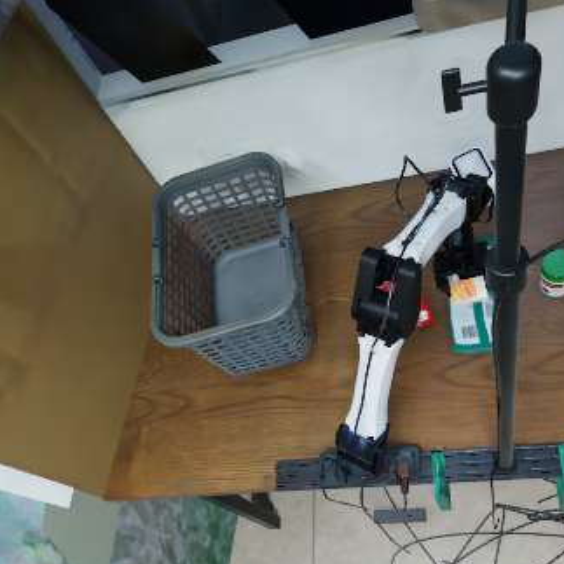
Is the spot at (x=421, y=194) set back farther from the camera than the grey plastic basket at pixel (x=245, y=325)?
yep

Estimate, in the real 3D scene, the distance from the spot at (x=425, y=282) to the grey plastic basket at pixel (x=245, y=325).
48 cm

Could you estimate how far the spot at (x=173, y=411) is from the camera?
131 cm

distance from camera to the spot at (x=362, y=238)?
140 cm

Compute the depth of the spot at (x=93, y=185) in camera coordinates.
133 cm

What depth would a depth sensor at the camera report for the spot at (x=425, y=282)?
127 cm

